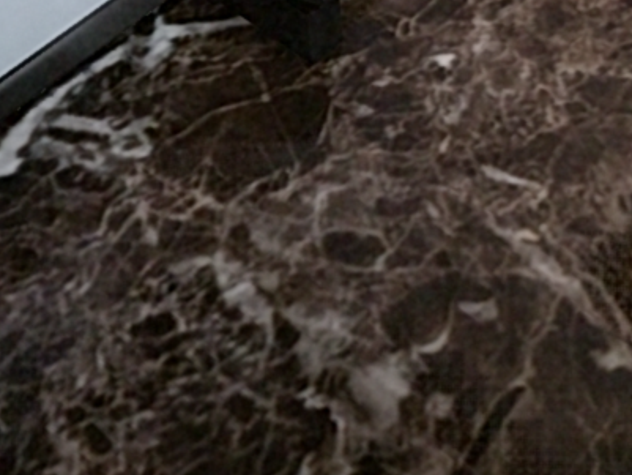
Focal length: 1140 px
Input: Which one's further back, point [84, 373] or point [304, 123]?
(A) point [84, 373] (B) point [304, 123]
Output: (B)
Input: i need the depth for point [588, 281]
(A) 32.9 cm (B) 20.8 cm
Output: (B)
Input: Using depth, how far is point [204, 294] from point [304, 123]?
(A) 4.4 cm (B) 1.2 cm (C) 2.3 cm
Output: (A)
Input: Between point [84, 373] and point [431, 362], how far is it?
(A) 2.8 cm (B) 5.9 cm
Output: (B)
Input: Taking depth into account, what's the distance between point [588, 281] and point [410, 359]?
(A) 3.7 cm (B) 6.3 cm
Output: (A)
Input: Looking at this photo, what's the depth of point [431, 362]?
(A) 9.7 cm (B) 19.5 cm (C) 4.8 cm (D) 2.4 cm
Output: (B)
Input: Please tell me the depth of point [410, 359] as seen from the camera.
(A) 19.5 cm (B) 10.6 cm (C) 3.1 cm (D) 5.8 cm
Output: (A)
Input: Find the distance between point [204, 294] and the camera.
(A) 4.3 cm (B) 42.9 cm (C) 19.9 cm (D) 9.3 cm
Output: (C)
